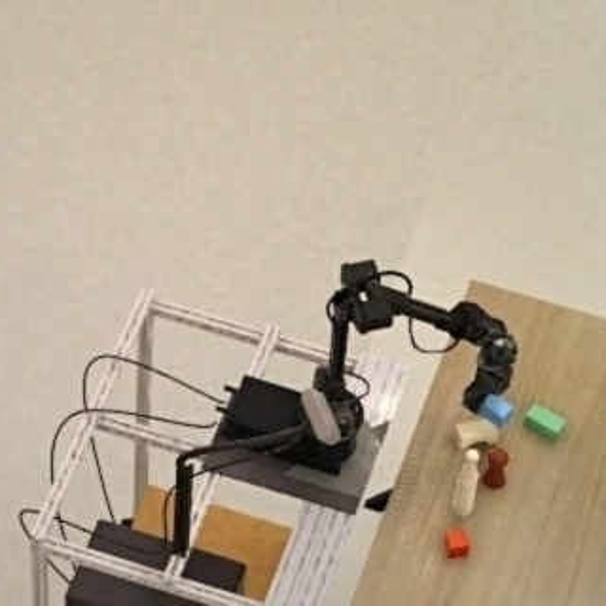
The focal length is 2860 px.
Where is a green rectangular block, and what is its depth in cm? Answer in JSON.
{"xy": [552, 428], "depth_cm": 435.0}
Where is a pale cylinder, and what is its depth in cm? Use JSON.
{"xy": [461, 504], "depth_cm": 426.3}
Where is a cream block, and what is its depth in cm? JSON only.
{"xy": [464, 438], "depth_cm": 433.7}
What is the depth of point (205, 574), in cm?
450.8
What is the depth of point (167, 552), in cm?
453.3
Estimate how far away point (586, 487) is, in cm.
432.1
